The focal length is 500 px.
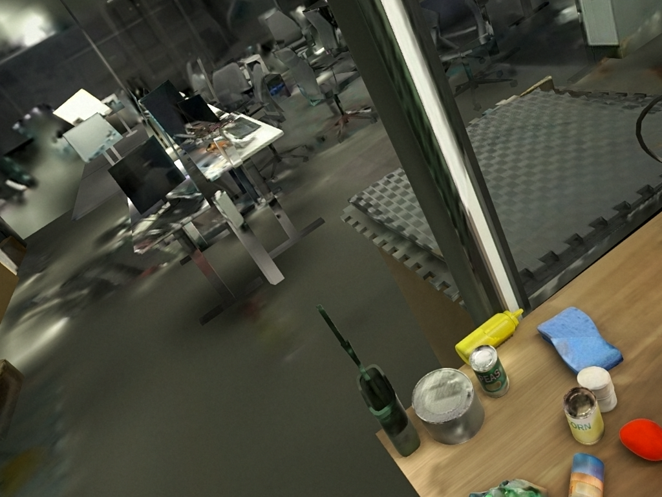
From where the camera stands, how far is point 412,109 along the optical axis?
0.654 metres

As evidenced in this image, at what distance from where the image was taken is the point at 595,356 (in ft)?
2.281

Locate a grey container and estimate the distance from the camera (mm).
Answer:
(451, 392), 724 mm

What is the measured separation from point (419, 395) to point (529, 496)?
20.1 cm

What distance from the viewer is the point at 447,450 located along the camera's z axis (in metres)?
0.715

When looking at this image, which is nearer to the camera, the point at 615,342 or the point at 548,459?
the point at 548,459

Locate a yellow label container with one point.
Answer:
[584,435]

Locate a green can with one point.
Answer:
(492, 377)

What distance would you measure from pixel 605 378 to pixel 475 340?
0.209m

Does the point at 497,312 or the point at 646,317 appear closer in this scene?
the point at 646,317

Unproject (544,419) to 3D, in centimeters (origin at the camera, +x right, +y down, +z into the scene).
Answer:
(29.0, 23.3, 68.4)

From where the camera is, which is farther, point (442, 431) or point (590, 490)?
point (442, 431)

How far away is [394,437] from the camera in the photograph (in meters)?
0.707

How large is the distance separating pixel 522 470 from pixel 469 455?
2.87 inches

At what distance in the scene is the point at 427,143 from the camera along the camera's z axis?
2.229ft

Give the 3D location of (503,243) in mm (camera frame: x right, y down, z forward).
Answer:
(271, -8, 792)

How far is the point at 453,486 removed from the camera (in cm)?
67.0

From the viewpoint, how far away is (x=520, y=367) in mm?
766

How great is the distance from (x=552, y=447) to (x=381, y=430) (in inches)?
10.03

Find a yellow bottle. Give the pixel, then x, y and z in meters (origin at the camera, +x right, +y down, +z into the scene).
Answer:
(489, 332), at (0.253, 0.135, 0.805)

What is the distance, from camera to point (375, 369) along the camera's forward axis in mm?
758
